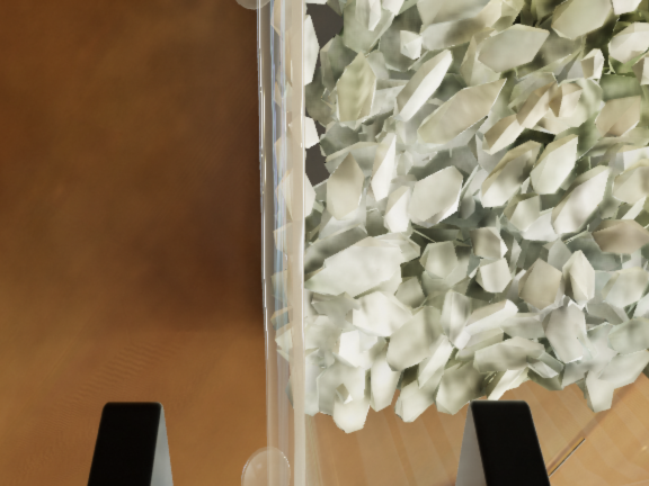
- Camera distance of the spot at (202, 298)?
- 24.3cm
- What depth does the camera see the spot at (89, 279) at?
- 23.1cm
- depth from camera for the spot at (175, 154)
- 22.2cm
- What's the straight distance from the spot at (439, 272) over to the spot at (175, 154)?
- 6.6cm
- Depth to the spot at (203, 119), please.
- 22.0cm
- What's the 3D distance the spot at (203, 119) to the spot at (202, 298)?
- 4.8cm
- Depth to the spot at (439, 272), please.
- 21.7cm
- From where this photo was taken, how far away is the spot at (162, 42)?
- 20.8cm
